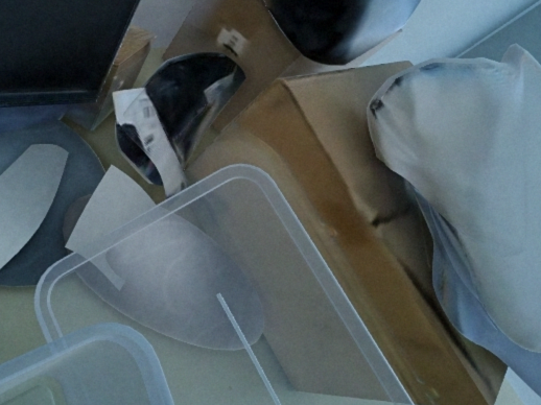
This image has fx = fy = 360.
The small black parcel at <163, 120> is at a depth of 0.38 m.
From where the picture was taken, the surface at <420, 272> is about 0.34 m away.
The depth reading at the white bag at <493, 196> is 0.29 m.
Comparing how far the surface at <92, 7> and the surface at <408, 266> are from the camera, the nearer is the surface at <92, 7>.
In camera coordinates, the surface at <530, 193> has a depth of 0.29 m.
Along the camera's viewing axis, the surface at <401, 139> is 0.32 m out.
